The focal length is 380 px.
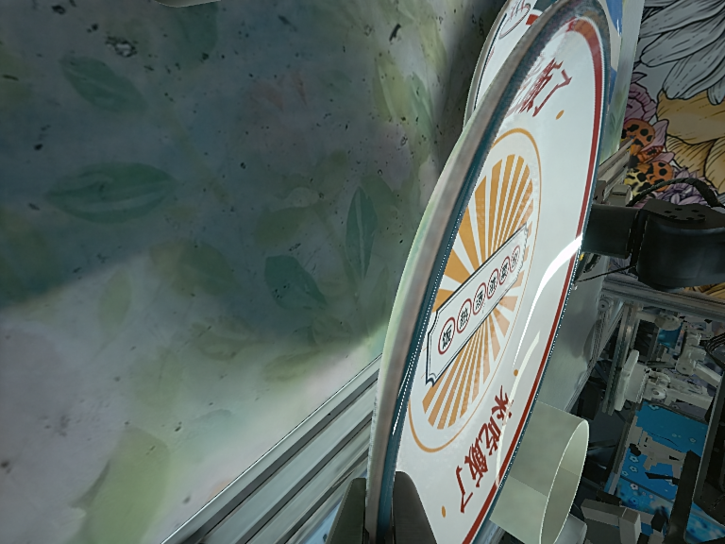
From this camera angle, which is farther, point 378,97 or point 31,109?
point 378,97

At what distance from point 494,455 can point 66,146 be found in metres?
0.22

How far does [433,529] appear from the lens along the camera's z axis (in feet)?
0.45

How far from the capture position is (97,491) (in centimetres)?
14.8

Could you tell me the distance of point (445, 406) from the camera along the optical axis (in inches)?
5.62

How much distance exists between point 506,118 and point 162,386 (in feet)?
0.53

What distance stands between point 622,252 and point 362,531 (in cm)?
48.9

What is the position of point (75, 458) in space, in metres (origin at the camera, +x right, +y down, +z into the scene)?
(-0.104, 0.068, 0.139)

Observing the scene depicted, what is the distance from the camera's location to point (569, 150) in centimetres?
17.0

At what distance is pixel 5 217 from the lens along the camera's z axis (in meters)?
0.11

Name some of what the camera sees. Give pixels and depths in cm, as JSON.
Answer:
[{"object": "white plate", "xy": [464, 298], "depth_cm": 13.2}]

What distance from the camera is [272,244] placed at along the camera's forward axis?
0.587 ft

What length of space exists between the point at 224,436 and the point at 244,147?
135 mm

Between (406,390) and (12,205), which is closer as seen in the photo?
(406,390)

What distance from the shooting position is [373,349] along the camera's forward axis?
257 mm

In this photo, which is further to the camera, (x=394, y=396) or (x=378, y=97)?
(x=378, y=97)

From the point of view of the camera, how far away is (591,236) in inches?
18.16

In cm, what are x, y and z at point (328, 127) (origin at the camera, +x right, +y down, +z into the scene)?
(-1.7, -7.1, 18.6)
